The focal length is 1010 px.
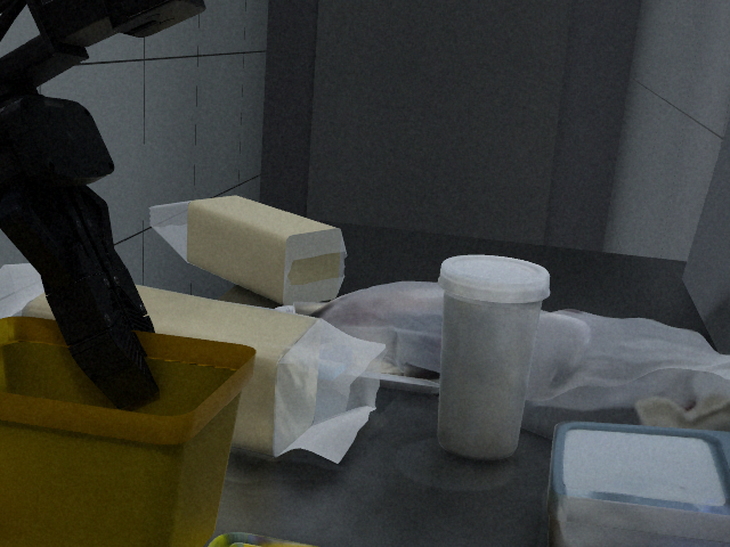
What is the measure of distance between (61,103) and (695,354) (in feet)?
1.670

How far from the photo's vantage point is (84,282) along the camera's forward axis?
0.533 m

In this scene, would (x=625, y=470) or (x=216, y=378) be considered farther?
(x=625, y=470)

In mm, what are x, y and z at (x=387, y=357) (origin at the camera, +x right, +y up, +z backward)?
(21, -79, -946)

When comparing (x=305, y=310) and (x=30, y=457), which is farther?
(x=305, y=310)

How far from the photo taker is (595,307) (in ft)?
3.963

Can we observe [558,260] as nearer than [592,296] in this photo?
No

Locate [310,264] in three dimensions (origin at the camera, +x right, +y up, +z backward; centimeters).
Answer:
(-6.1, 1.0, -112.3)

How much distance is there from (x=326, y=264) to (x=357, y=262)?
20.5 cm

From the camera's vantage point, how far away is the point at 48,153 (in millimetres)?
523

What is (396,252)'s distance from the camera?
1416 millimetres

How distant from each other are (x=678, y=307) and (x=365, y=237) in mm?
471

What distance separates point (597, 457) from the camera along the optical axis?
660 mm

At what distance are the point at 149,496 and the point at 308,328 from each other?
0.298 meters

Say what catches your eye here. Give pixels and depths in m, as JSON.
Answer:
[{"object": "frosted tall jar", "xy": [499, 364], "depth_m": 0.731}]

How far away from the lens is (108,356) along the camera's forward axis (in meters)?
0.537

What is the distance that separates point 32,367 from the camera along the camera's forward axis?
57.3cm

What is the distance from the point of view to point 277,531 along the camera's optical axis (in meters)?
0.632
